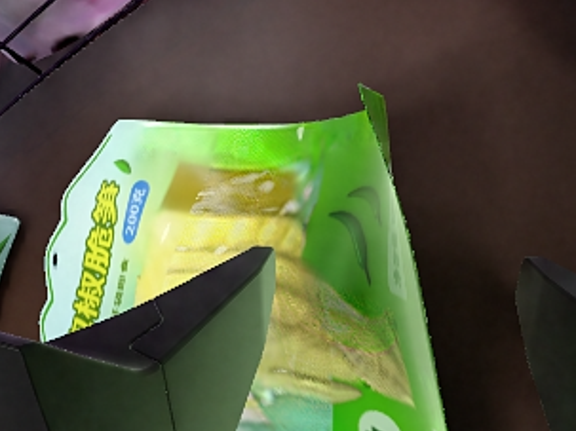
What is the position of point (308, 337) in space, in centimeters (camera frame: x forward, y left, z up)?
(15.5, -0.6, -3.6)

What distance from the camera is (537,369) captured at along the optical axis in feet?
0.293

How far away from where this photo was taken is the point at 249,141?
193 mm

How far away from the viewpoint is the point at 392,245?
12.1cm

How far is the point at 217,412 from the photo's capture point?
0.079 metres

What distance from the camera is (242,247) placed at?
0.603 ft

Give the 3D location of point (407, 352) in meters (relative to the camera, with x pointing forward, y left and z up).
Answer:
(0.119, -0.027, -0.032)

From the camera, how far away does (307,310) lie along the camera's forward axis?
158mm

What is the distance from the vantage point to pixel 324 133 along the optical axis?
173 mm

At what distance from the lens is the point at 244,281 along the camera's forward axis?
3.41 inches

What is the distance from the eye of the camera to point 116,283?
0.668 feet

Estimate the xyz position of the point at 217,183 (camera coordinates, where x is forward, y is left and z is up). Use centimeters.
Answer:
(19.7, 2.6, 1.2)
